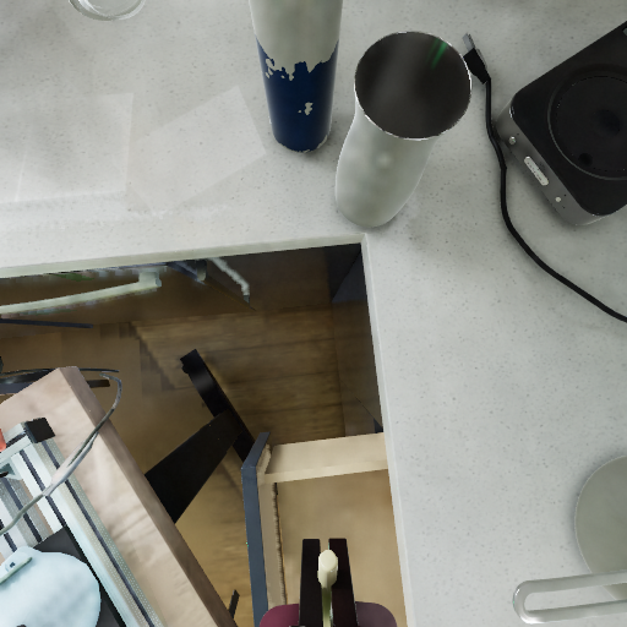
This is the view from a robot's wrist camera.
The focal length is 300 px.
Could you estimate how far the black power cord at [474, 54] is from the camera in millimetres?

around 352mm

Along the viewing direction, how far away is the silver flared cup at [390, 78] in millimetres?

around 237mm

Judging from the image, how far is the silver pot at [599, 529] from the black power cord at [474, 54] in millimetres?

around 530mm

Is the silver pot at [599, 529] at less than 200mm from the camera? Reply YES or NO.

NO

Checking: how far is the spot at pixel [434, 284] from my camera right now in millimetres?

around 352mm

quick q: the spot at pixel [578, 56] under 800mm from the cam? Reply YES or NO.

YES

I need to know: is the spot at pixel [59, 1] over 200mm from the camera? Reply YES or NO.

YES

